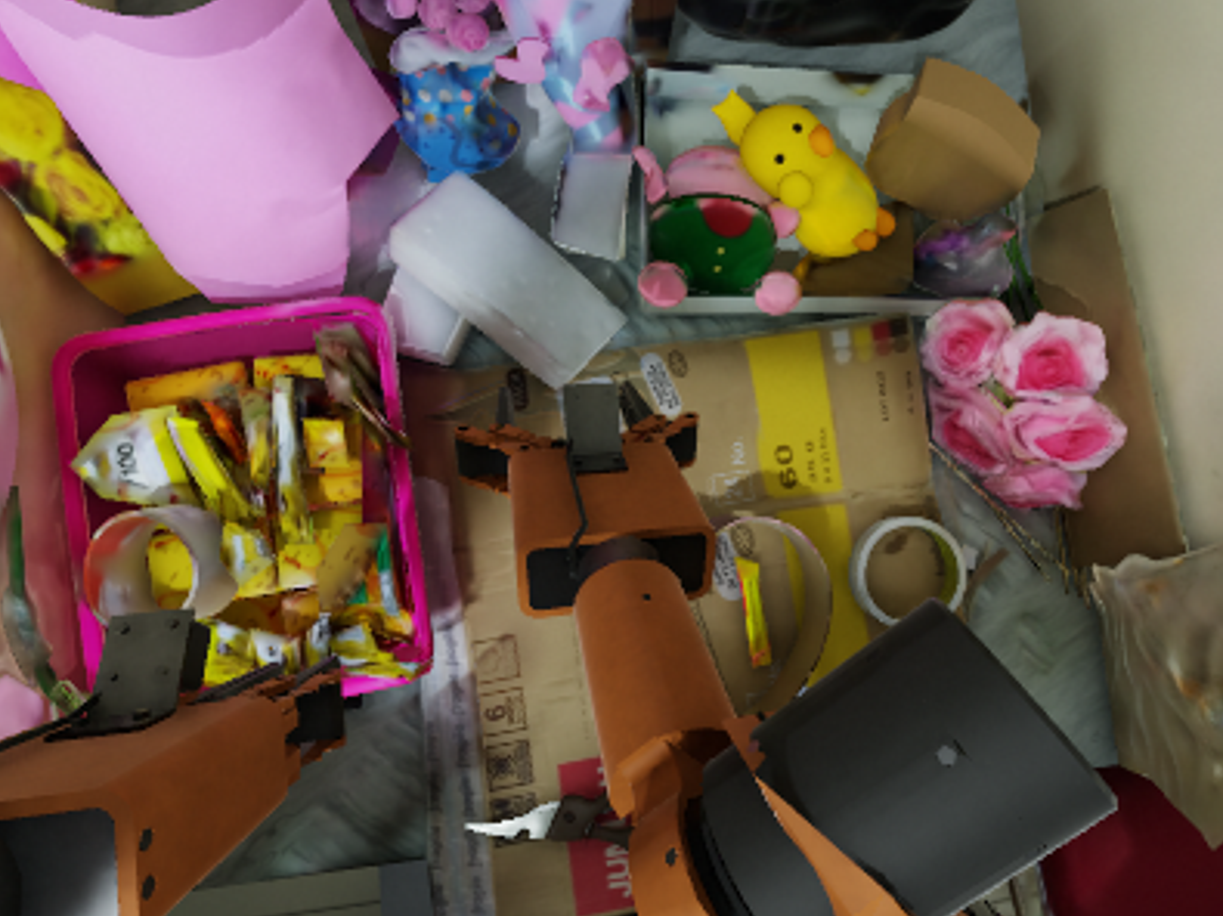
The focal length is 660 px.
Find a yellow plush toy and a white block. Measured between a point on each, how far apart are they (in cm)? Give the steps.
Yellow plush toy: at (834, 187), depth ≈ 52.0 cm
White block: at (583, 199), depth ≈ 50.6 cm
Offset in the image plane ≈ 19.6 cm
Depth offset = 52.0 - 50.6 = 1.4 cm
Total distance = √(offset in the image plane² + depth offset²) = √(19.6² + 1.4²) = 19.6 cm
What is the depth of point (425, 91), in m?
0.48
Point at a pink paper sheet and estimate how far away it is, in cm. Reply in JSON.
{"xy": [193, 109], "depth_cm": 33.6}
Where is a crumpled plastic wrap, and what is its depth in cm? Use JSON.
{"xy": [1218, 682], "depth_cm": 47.3}
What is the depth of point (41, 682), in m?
0.42
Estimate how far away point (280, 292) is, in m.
0.51
